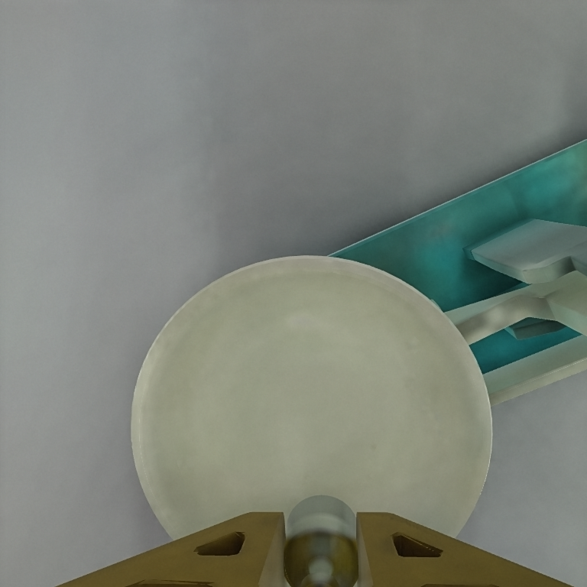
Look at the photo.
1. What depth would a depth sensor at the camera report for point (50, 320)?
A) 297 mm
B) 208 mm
B
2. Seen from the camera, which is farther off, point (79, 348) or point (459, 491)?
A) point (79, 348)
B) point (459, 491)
A
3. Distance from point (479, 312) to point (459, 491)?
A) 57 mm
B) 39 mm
B
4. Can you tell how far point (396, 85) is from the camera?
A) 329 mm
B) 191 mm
B
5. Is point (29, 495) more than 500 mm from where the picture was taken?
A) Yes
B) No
B
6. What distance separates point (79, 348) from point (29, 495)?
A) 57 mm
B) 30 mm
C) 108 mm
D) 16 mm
A
